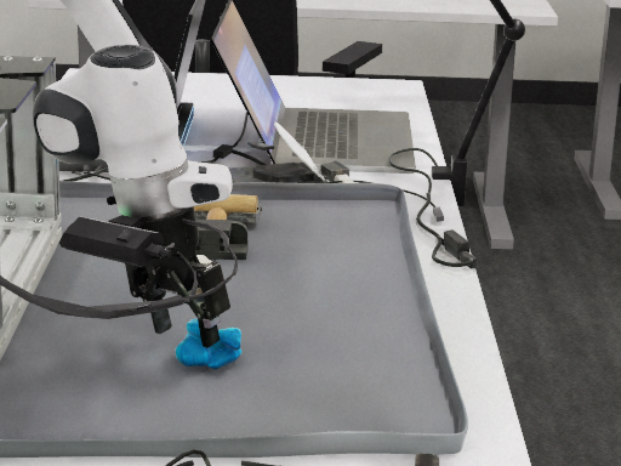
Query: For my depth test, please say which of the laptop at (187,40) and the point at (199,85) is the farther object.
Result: The point at (199,85).
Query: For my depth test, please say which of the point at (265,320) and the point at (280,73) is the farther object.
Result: The point at (280,73).
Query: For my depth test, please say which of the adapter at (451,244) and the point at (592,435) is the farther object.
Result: The point at (592,435).
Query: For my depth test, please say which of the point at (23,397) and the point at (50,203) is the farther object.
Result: The point at (50,203).
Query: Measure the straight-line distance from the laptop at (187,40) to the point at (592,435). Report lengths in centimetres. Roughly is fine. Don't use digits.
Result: One hundred forty-three centimetres.
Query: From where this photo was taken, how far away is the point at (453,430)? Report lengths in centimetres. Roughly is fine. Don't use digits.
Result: One hundred forty-four centimetres.
